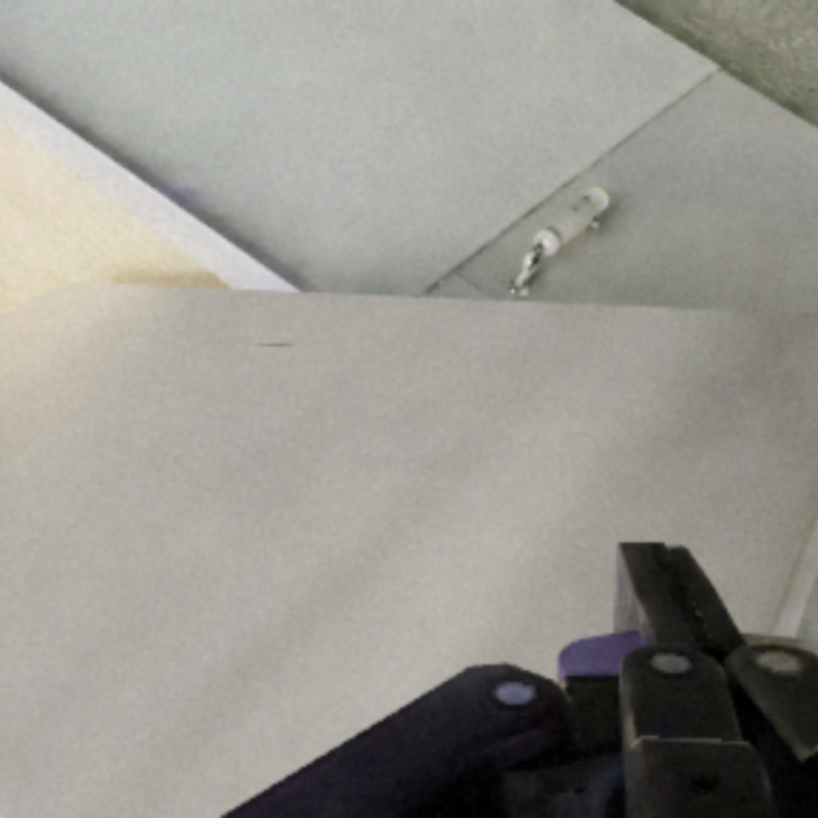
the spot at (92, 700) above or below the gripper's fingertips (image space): Below
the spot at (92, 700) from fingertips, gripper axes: 10.7cm to the left; 4.5cm down; 5.0cm forward
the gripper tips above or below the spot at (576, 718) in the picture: Above
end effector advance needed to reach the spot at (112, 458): 16.5cm
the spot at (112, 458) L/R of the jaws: Left
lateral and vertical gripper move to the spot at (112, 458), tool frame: 13.5cm to the left; 2.7cm down
